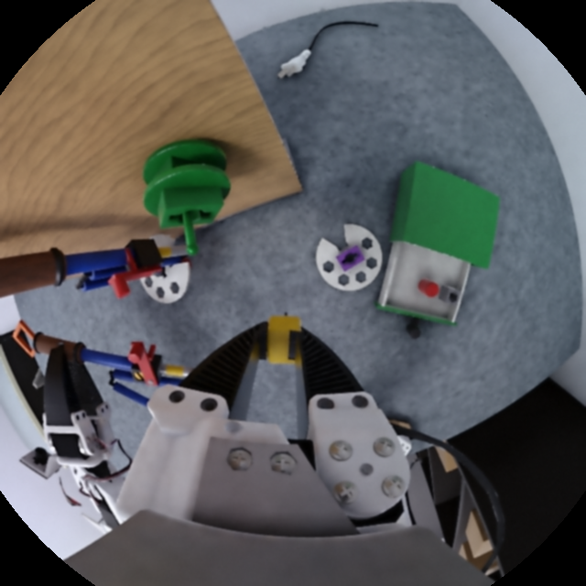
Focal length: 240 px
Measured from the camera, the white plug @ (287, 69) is eighteen centimetres away.
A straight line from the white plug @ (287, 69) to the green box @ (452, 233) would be twenty-four centimetres long.
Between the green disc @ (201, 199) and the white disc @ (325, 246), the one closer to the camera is the green disc.
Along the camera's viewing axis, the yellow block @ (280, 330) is eleven centimetres out.
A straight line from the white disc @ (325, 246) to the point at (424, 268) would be ten centimetres long.
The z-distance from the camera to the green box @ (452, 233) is seventeen centimetres.
